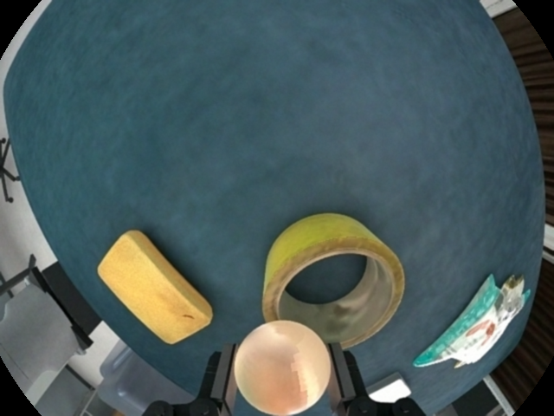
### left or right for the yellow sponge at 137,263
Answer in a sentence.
Measured against the claw, the yellow sponge lies left.

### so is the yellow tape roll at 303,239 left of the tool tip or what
No.

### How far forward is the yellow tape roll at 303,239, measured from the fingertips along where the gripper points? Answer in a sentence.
The forward offset of the yellow tape roll at 303,239 from the gripper's fingertips along the approach axis is 5.0 centimeters.

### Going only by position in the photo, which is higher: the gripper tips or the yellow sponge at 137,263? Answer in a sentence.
In the photo, the yellow sponge at 137,263 appears higher than the gripper tips.

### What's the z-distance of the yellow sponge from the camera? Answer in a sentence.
The camera sees the yellow sponge at a depth of 15.2 centimeters.

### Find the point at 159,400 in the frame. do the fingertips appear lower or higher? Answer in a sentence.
The fingertips are higher in the frame.

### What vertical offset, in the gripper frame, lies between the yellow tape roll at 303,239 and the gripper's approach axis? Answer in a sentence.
In the eye-in-hand camera, the up/down gap between the gripper's aim and the yellow tape roll at 303,239 is 5.3 centimeters up.

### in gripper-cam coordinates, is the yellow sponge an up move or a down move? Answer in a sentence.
The gripper, to aim squarely at the yellow sponge, must move in the image up.

